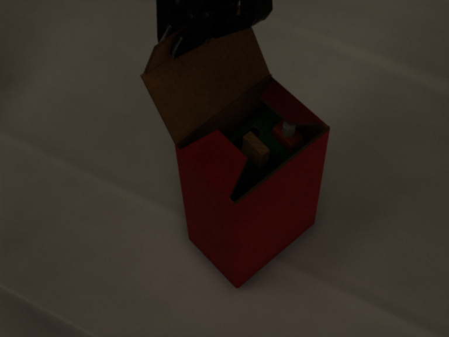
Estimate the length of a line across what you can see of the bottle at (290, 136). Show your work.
Physical size ≈ 2.5 cm
Edges: (277, 123), (299, 146)
Apparent size = √((299 − 277)² + (146 − 123)²) = 32 px
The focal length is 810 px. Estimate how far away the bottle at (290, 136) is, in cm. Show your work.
Distance from the camera = focal length × physical size / apparent size = 810 × 2.5 / 32 = 63.3 cm
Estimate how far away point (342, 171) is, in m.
0.77
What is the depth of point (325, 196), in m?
0.76
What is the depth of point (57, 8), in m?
0.88
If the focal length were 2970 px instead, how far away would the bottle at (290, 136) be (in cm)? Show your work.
Distance from the camera = focal length × physical size / apparent size = 2970 × 2.5 / 32 = 232.0 cm
